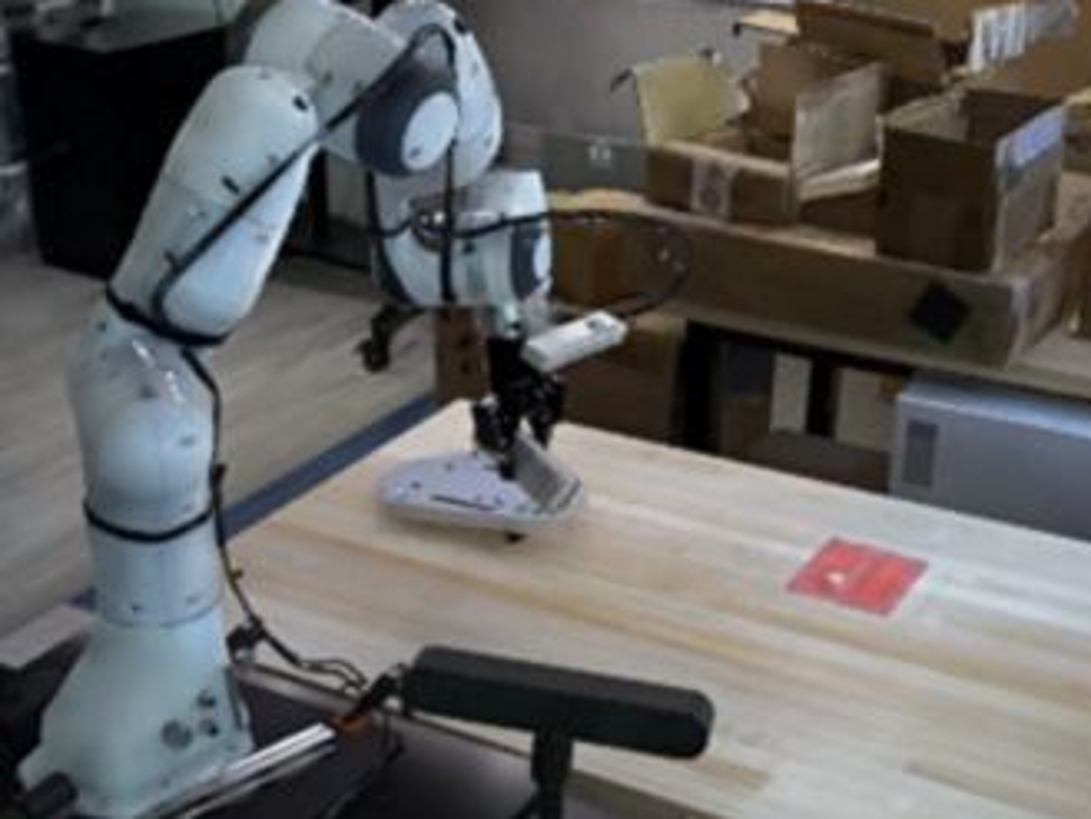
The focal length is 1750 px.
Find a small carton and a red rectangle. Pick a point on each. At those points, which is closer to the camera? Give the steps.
Small carton: at (814, 124), depth ≈ 284.5 cm
Red rectangle: at (863, 562), depth ≈ 212.7 cm
Depths: 212.7 < 284.5
Closer: red rectangle
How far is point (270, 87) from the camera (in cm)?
138.9
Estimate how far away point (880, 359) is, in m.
2.887
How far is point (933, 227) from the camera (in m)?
2.679
